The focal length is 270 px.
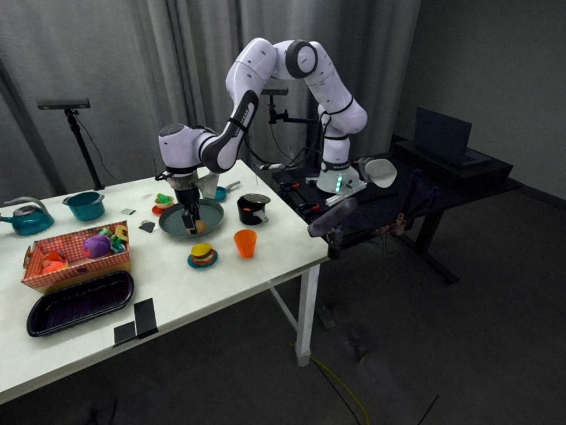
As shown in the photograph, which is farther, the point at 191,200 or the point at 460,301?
the point at 460,301

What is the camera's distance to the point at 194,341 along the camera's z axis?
4.814 feet

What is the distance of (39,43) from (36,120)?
390 mm

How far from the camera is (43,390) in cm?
125.7

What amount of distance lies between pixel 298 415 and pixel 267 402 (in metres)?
0.149

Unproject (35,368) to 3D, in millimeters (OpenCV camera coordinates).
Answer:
(-579, 366, 626)

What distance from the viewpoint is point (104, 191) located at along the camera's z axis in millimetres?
1285

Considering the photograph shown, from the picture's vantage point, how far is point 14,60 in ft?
4.293

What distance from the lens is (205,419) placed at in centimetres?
117.8

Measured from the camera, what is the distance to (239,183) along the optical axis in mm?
1324

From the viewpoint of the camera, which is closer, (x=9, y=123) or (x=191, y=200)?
(x=191, y=200)

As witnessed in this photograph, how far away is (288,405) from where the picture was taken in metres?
1.225

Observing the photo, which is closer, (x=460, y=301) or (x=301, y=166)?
(x=460, y=301)

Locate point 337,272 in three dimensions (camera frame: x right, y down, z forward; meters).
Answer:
(0.390, 0.425, 1.898)

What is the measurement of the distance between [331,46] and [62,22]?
167.3cm

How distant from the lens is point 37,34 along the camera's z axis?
1.307 m

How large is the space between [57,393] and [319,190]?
155.6cm
